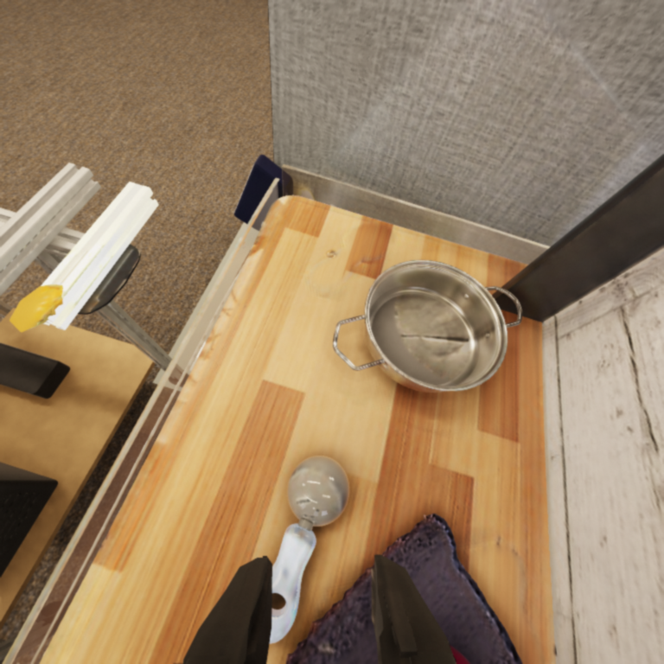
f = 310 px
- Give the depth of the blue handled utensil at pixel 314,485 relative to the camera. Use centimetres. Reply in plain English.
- From the viewpoint of this photo, the blue handled utensil at pixel 314,485 is 16.6cm away.
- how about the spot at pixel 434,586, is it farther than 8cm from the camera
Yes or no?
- Yes.
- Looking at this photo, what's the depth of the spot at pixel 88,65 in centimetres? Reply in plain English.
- The spot at pixel 88,65 sits 119.2cm from the camera.
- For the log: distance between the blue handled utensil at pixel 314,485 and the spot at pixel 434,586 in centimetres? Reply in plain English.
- From the blue handled utensil at pixel 314,485 to the spot at pixel 434,586 it is 8.0cm.
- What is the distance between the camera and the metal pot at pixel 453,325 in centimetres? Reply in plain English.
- The z-distance from the camera to the metal pot at pixel 453,325 is 24.2cm.
